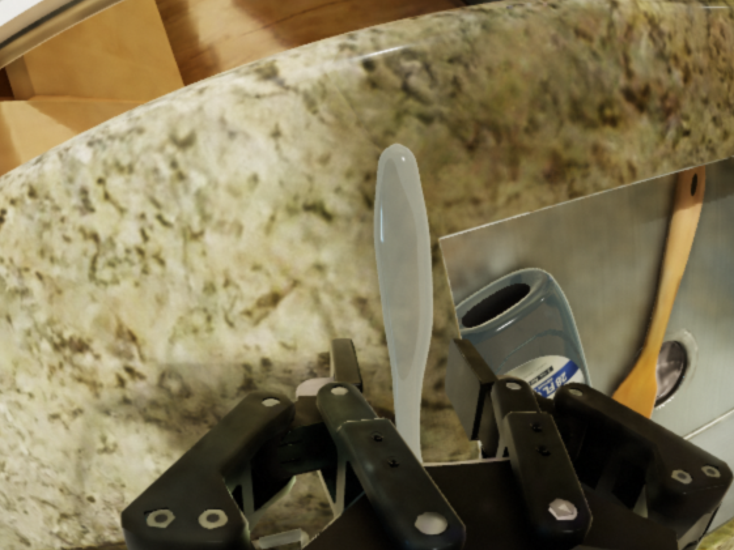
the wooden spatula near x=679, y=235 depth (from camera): 38.4 cm
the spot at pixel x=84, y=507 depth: 22.2 cm
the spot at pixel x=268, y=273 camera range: 19.3 cm
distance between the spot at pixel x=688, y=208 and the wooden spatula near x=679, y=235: 2.7 cm
